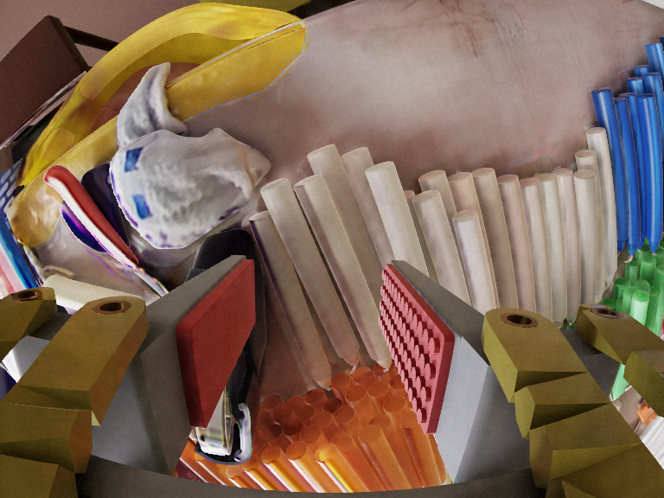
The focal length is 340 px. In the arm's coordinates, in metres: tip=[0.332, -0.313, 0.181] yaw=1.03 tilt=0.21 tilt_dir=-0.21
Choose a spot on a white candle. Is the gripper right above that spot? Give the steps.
White candle: at (470, 251)
Going straight down, the gripper lands at: (306, 193)
Offset right in the picture: about 0.134 m
Offset up in the picture: about -0.042 m
Picture right, in the arm's axes = (cos(yaw), sin(yaw)) = (cos(1.03), sin(1.03)) = (0.515, 0.857)
Picture up, in the arm's axes = (-sin(yaw), cos(yaw)) = (-0.857, 0.515)
Move = offset right * picture right + offset up * picture up = 0.134 * (0.515, 0.857) + (-0.042) * (-0.857, 0.515) = (0.105, 0.093) m
Target = tip + move = (0.332, -0.313) + (0.105, 0.093) = (0.437, -0.220) m
Distance to move = sqrt(0.105^2 + 0.093^2) = 0.140 m
Lined up (within 0.02 m)? 0.140 >= 0.02, so no
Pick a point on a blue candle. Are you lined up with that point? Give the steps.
Blue candle: at (632, 200)
Going straight down, the gripper lands at: (306, 193)
Offset right in the picture: about 0.365 m
Offset up in the picture: about 0.015 m, ignoring height (the point only appears below the landing spot because of the viewpoint)
Picture right, in the arm's axes = (cos(yaw), sin(yaw)) = (cos(1.03), sin(1.03)) = (0.515, 0.857)
Picture up, in the arm's axes = (-sin(yaw), cos(yaw)) = (-0.857, 0.515)
Move = offset right * picture right + offset up * picture up = 0.365 * (0.515, 0.857) + 0.015 * (-0.857, 0.515) = (0.175, 0.321) m
Target = tip + move = (0.332, -0.313) + (0.175, 0.321) = (0.507, 0.008) m
Distance to move = sqrt(0.175^2 + 0.321^2) = 0.366 m
Lined up (within 0.02 m)? 0.366 >= 0.02, so no
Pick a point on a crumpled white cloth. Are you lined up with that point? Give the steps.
Crumpled white cloth: at (145, 169)
Going straight down, the gripper lands at: (306, 193)
Offset right in the picture: about -0.116 m
Offset up in the picture: about 0.022 m
Picture right, in the arm's axes = (cos(yaw), sin(yaw)) = (cos(1.03), sin(1.03)) = (0.515, 0.857)
Picture up, in the arm's axes = (-sin(yaw), cos(yaw)) = (-0.857, 0.515)
Move = offset right * picture right + offset up * picture up = -0.116 * (0.515, 0.857) + 0.022 * (-0.857, 0.515) = (-0.079, -0.088) m
Target = tip + move = (0.332, -0.313) + (-0.079, -0.088) = (0.253, -0.401) m
Distance to move = sqrt((-0.079)^2 + (-0.088)^2) = 0.118 m
Lined up (within 0.02 m)? 0.118 >= 0.02, so no
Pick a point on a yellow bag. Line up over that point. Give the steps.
Yellow bag: at (207, 37)
Going straight down, the gripper lands at: (306, 193)
Offset right in the picture: about -0.114 m
Offset up in the picture: about 0.149 m
Picture right, in the arm's axes = (cos(yaw), sin(yaw)) = (cos(1.03), sin(1.03)) = (0.515, 0.857)
Picture up, in the arm's axes = (-sin(yaw), cos(yaw)) = (-0.857, 0.515)
Move = offset right * picture right + offset up * picture up = -0.114 * (0.515, 0.857) + 0.149 * (-0.857, 0.515) = (-0.186, -0.021) m
Target = tip + move = (0.332, -0.313) + (-0.186, -0.021) = (0.146, -0.334) m
Distance to move = sqrt((-0.186)^2 + (-0.021)^2) = 0.187 m
Already lined up (within 0.02 m)? 0.187 >= 0.02, so no
